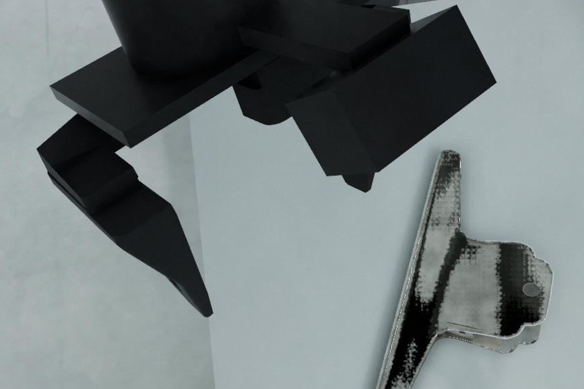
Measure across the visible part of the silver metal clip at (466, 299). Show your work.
Real span ≈ 8.0 cm
Edge pixels: (404, 283), (544, 320)
Span in the image = √((544 − 404)² + (320 − 283)²) = 145 px
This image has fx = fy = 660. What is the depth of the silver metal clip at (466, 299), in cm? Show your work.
Distance = focal length × real span / span in the image = 660 × 8.0 / 145 = 36.4 cm
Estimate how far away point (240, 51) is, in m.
0.211
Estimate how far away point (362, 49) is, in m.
0.156
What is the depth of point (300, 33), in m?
0.172
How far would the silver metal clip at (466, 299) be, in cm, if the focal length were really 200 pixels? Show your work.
Distance = focal length × real span / span in the image = 200 × 8.0 / 145 = 11.0 cm
